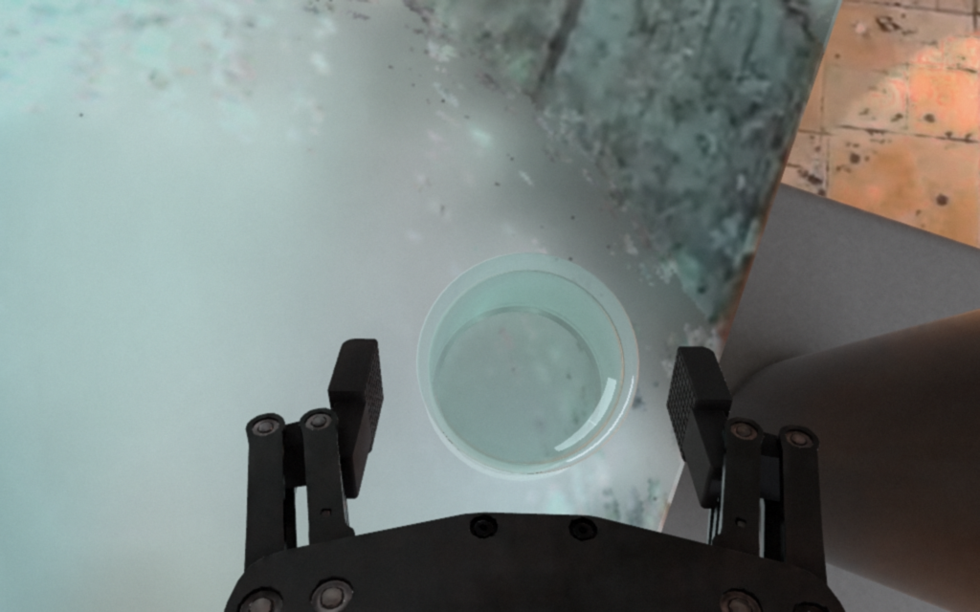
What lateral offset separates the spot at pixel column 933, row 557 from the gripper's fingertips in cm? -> 19.7 to the right
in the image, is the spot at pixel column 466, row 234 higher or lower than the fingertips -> Higher.
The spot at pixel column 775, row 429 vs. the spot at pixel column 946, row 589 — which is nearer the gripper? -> spot at pixel column 946, row 589
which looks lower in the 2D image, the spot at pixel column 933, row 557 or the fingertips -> The spot at pixel column 933, row 557.
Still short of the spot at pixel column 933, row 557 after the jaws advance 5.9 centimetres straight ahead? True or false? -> True.
